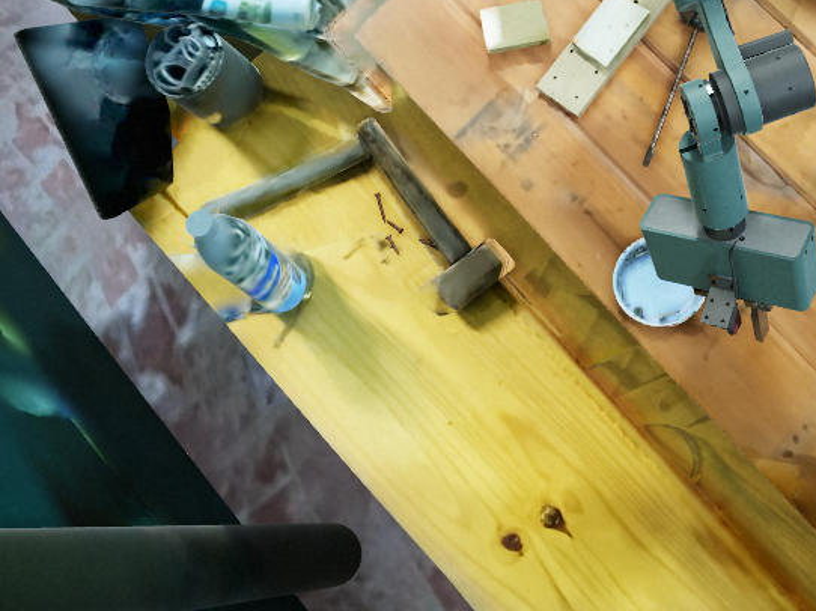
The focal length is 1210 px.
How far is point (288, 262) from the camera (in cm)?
141.6
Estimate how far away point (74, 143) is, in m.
1.512
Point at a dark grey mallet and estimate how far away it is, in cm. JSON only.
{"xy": [490, 265], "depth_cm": 140.0}
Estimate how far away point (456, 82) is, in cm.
134.2
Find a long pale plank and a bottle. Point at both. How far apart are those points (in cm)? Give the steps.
Long pale plank: at (580, 75), depth ≈ 130.9 cm
Bottle: at (225, 244), depth ≈ 128.2 cm
Offset in the image plane ≈ 41.9 cm
Depth offset = 130.9 - 128.2 = 2.7 cm
Total distance = sqrt(offset in the image plane^2 + depth offset^2) = sqrt(41.9^2 + 2.7^2) = 42.0 cm
